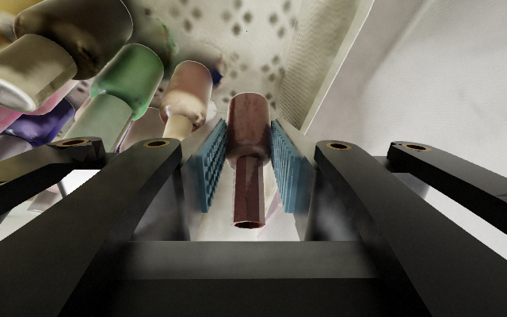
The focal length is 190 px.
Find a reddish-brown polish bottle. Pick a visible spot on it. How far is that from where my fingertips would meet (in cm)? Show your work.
Where the fingertips would meet: at (248, 138), depth ≈ 11.4 cm
Reddish-brown polish bottle: at (247, 147), depth ≈ 9.8 cm
Forward = object depth - fingertip depth = 9.8 - 11.4 = -1.6 cm
Right of the fingertips ≈ 0.0 cm
Down from the fingertips ≈ 0.6 cm
Distance = √(forward² + right² + down²) = √((-1.6)² + 0.0² + 0.6²) = 1.7 cm
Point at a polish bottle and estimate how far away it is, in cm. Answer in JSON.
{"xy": [188, 100], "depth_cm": 10.3}
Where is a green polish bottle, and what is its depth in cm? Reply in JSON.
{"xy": [138, 83], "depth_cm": 10.2}
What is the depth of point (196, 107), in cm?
10.6
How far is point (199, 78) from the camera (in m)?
0.118
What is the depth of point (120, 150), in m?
0.135
